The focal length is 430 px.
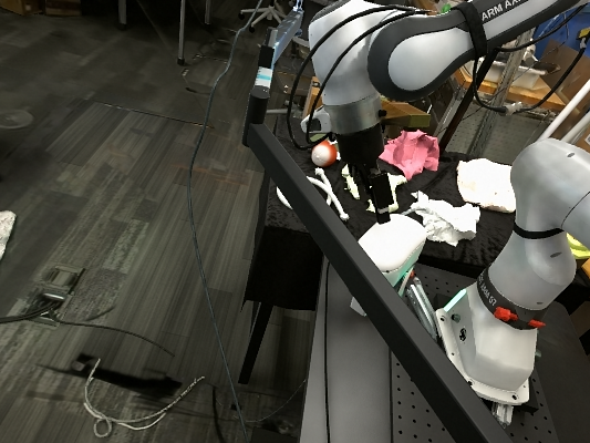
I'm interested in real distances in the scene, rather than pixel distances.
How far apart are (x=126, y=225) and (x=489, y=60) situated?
1726 millimetres

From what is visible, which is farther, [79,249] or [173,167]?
[173,167]

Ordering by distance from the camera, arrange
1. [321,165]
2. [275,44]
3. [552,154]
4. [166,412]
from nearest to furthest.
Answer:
[275,44]
[552,154]
[321,165]
[166,412]

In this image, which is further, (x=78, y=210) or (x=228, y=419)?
(x=78, y=210)

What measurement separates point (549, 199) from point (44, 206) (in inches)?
85.38

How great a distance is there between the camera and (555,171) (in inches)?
25.36

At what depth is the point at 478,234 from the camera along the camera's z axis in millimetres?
1240

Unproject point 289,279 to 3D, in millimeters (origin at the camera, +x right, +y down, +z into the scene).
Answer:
(-16, 161, 1181)

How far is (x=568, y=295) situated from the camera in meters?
1.20

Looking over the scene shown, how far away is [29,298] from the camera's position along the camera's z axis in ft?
5.59

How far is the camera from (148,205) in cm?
226.0

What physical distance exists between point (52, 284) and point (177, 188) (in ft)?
2.83

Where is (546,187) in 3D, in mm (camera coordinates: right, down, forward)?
(377, -51, 652)

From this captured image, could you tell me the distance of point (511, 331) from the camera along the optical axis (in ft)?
2.44

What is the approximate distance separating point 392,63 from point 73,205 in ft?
6.71

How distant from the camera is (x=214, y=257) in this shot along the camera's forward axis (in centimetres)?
209.8

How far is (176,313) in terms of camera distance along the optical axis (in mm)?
1814
